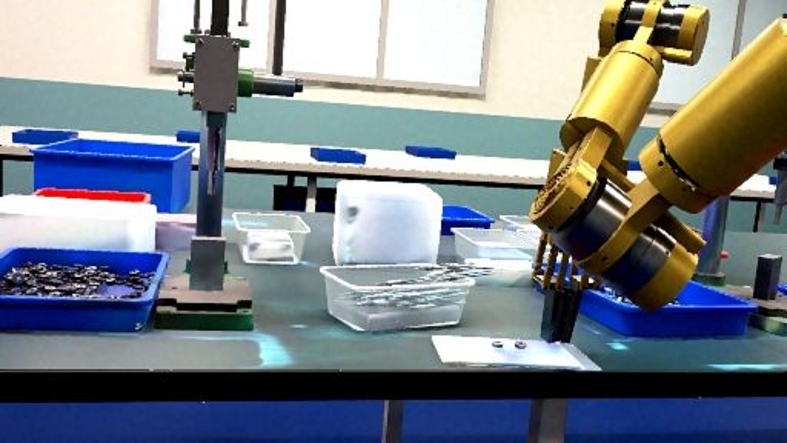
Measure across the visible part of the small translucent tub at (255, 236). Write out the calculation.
Real size ≈ 11.1 cm
Edges: (238, 237), (304, 240)
Size in the image = √((304 - 238)² + (240 - 237)²) = 66 px
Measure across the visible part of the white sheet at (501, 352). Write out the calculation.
Real size ≈ 19.1 cm
Edges: (436, 349), (586, 357)
Size in the image = √((586 - 436)² + (357 - 349)²) = 150 px
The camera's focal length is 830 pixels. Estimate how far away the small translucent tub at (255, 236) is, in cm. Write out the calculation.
Depth = focal length × real size / size in the image = 830 × 11.1 / 66 = 139.6 cm
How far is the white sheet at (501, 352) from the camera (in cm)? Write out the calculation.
Depth = focal length × real size / size in the image = 830 × 19.1 / 150 = 105.7 cm
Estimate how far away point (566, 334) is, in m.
1.034
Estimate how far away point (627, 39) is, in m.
0.900
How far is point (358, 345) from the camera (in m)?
1.009
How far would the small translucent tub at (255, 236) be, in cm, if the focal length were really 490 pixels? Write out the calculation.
Depth = focal length × real size / size in the image = 490 × 11.1 / 66 = 82.4 cm
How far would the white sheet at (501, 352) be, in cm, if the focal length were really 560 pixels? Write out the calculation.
Depth = focal length × real size / size in the image = 560 × 19.1 / 150 = 71.3 cm
